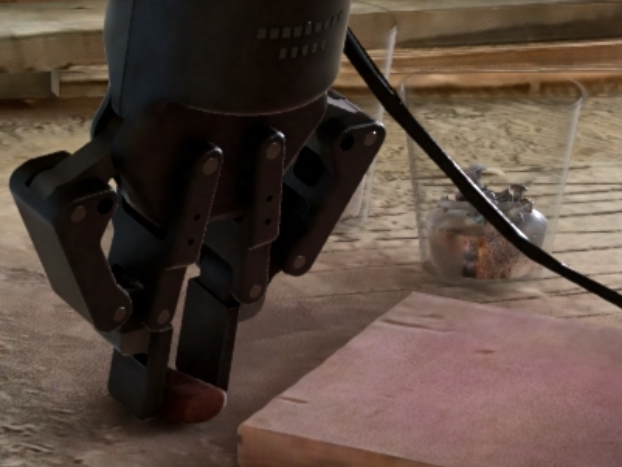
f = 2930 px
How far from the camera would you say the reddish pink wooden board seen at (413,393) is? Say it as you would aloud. Nine hundred fifty-eight millimetres.
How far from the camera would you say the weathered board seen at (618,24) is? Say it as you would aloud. One thousand three hundred forty-one millimetres.
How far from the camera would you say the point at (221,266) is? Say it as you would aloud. Nine hundred sixty-eight millimetres.
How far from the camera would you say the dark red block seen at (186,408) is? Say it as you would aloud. Nine hundred sixty-two millimetres.
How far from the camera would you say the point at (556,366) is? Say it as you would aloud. Nine hundred eighty-one millimetres.
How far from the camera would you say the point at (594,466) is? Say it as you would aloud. Nine hundred five millimetres.
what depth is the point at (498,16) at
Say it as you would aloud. One thousand three hundred twenty-four millimetres.
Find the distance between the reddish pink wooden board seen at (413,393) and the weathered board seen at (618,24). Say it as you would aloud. Four hundred twenty-four millimetres.
